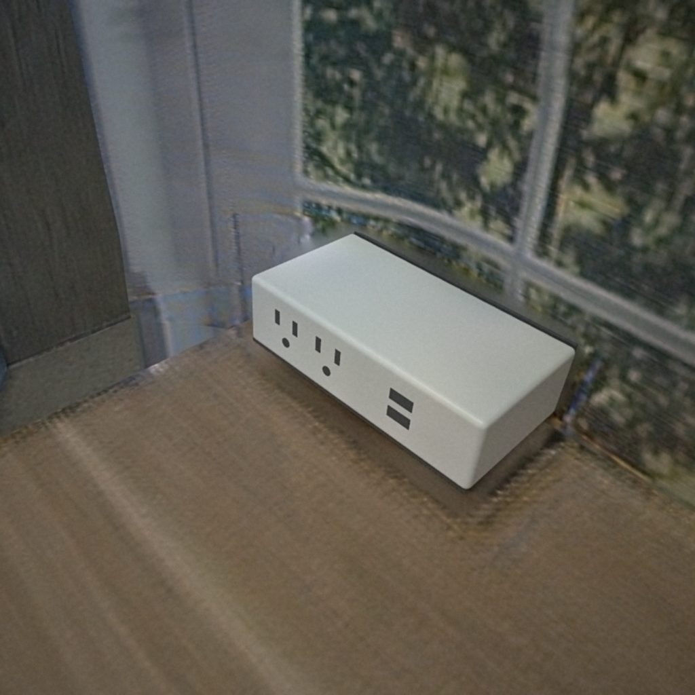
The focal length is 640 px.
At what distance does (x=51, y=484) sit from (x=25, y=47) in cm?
131.6

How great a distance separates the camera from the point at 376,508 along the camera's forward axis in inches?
10.20

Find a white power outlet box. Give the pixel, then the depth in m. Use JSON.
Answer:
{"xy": [499, 375], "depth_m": 0.266}

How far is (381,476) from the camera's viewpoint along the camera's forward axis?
0.273 m

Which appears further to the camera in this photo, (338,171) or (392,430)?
(338,171)

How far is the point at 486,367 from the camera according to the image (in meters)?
0.270

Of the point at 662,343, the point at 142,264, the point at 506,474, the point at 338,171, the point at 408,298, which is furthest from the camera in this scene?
the point at 142,264

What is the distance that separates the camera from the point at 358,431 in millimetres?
293

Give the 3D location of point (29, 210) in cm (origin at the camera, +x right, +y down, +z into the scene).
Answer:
(-71.3, -30.8, 143.3)

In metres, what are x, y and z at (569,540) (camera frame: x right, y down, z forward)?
(0.088, 0.076, 0.253)

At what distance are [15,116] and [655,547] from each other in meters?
1.449

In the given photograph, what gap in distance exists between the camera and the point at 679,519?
0.265 meters

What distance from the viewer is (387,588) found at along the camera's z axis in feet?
0.758

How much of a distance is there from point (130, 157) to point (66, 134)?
120.8cm

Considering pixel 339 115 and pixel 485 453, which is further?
pixel 339 115

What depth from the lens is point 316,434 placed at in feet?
0.950

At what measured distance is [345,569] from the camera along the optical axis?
236 millimetres

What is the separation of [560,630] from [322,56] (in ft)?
0.895
